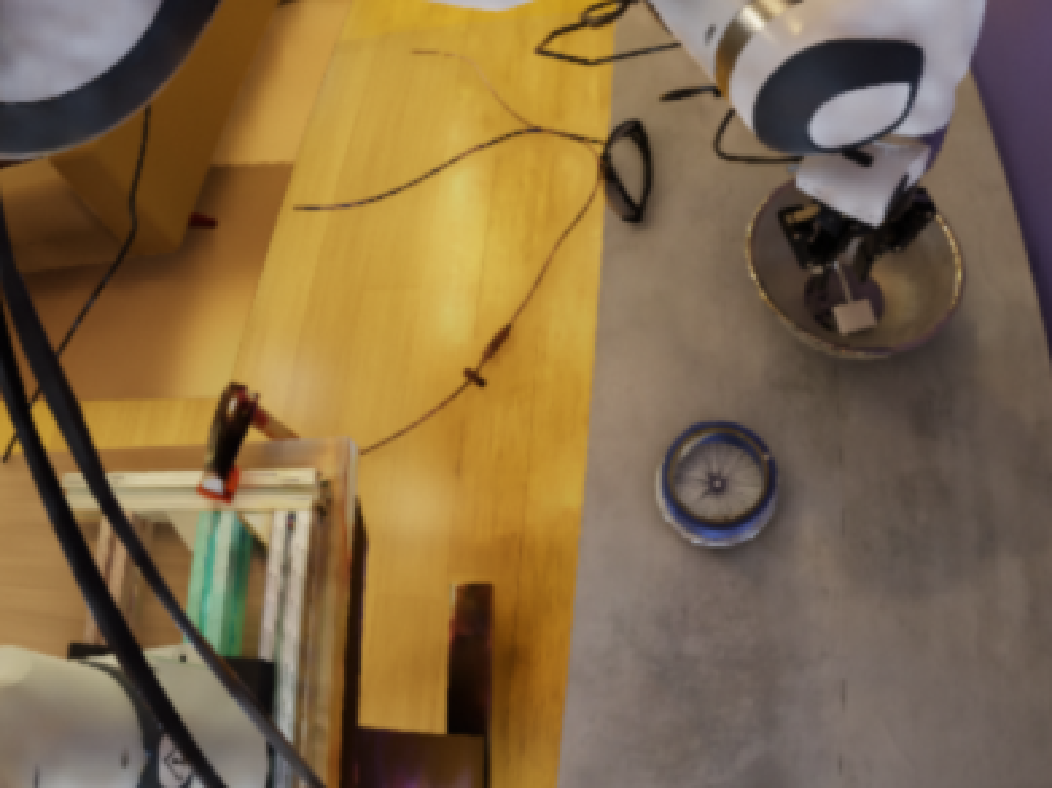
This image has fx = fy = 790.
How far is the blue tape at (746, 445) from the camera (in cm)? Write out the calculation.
Actual size ~ 9.4 cm
Edges: (661, 478), (777, 478)
Size in pixels = 777 - 661 = 116 px
Depth = focal length * actual size / size in pixels = 790 * 9.4 / 116 = 64.0 cm
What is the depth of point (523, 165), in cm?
183.6
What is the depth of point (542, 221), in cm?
175.2
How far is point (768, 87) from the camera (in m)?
0.386
